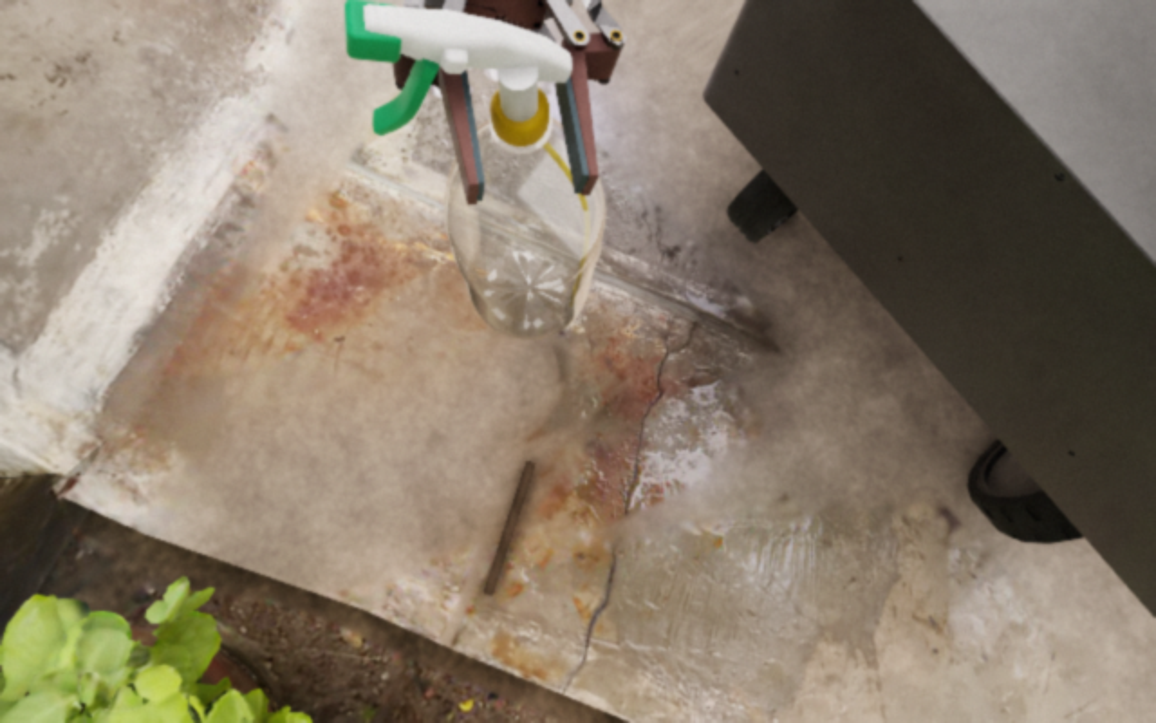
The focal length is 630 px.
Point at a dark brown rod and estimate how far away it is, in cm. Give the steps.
Pixel: (488, 590)
Endpoints: (487, 594), (531, 462)
Span in pixels = √((531 − 487)² + (594 − 462)²) = 139 px
Real span ≈ 13.3 cm
Distance from the camera = focal length × real span / span in pixels = 630 × 13.3 / 139 = 60.3 cm
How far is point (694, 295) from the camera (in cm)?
67.4
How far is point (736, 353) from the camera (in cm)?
66.9
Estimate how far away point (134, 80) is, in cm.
66.9
